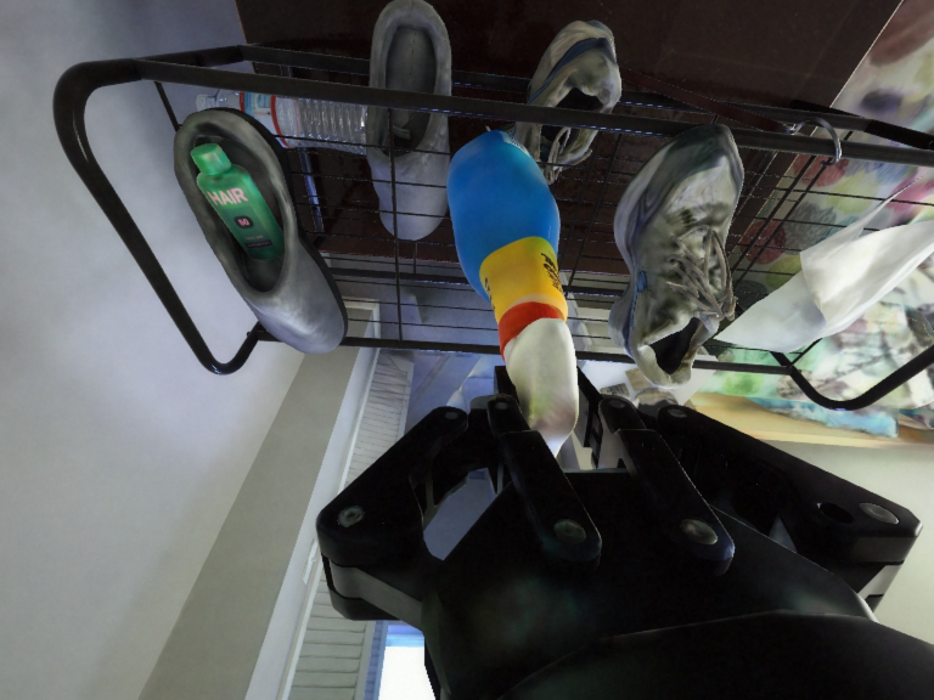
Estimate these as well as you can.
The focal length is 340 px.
### If the hand keeps moving straight where it points, how far until the fingertips are level with the blue spray bottle @ [516, 261]? (in inches) Reply in plain English.
The along-axis distance from the fingertips to the blue spray bottle @ [516, 261] works out to 2.0 inches.

### In the approach direction, what's the distance between the fingertips and the black shoe rack @ [67, 96]? (in inches) Reply in plain English.
Only counting the approach direction, the black shoe rack @ [67, 96] is forward of the fingertip plane by 4.6 inches.

### Determine the displacement, expressed in the gripper frame, that brings the fingertips to the sneaker @ [707, 165]. (in inches) Reply in plain English.
Seen from the gripper's frame, the fingertips reach the sneaker @ [707, 165] by moving 6.5 inches right, 4.6 inches up and 6.4 inches forward.

### How should I move, left or right, to get my gripper in line with the crumpled white paper towel @ [857, 284]? Reply in plain English.
To line up with the crumpled white paper towel @ [857, 284], the gripper must shift right.

### How far should the hand move laterally to line up with the black shoe rack @ [67, 96]? (in inches) Reply in plain English.
In the left-right direction, the black shoe rack @ [67, 96] is displaced from the claw by 11.5 inches left.

### How far ahead along the tool axis is the crumpled white paper towel @ [857, 284] from the TCP? (in inches) Reply in plain English.
To be level with the crumpled white paper towel @ [857, 284], the gripper must still advance 8.4 inches.

### If the end effector wanted to touch the wooden hanger @ [748, 120], how should it shift along each of its own axes? (in inches) Reply in plain English.
My fingers reach the wooden hanger @ [748, 120] once I move 10.7 inches right, 7.0 inches up and 10.9 inches forward.

### With a tolerance of 1 inch, is the gripper pointed at the blue spray bottle @ [516, 261]? True or false?
false

